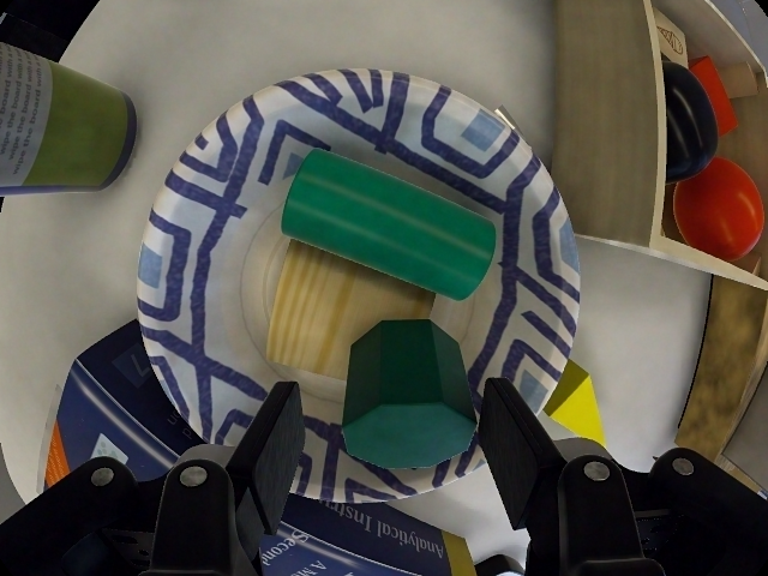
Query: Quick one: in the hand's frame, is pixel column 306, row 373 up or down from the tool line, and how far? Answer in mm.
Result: down 12 mm
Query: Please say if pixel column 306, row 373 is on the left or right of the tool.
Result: left
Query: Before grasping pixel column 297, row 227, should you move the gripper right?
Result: no
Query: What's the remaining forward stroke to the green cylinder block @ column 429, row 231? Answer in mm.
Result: 7 mm
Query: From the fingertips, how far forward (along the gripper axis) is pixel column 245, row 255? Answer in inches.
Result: 1.4 in
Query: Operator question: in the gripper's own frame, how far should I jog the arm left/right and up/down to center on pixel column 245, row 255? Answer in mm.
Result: left 55 mm, up 39 mm
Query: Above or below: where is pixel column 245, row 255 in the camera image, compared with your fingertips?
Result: above
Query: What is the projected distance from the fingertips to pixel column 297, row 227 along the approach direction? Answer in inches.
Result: 0.3 in
